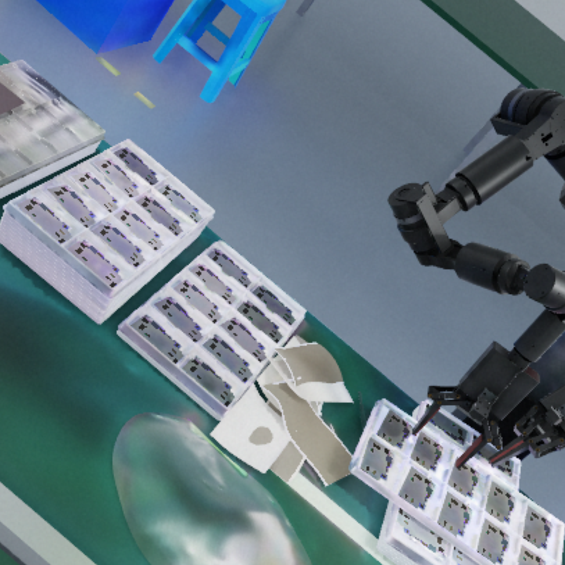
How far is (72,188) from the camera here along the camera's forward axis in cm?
165.6

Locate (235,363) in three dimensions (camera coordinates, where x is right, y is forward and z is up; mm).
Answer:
(-80, 1652, -136)

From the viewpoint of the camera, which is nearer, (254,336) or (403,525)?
(403,525)

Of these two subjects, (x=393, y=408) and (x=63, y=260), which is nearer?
(x=63, y=260)

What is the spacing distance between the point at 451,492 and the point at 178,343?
0.542 m

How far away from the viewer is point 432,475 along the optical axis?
66.78 inches

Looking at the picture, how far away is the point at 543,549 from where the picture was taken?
1716 millimetres

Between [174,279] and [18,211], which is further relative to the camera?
[174,279]

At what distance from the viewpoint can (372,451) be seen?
1.665 meters

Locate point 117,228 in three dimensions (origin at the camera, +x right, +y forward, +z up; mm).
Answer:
(-280, 1645, 92)

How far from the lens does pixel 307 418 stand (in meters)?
1.689

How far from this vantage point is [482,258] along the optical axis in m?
1.677

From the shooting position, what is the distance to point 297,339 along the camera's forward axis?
1.844 meters

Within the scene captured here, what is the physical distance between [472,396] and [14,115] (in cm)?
93.9

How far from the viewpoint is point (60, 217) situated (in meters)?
1.581

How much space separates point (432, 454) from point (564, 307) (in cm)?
37.6

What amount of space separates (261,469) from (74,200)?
545mm
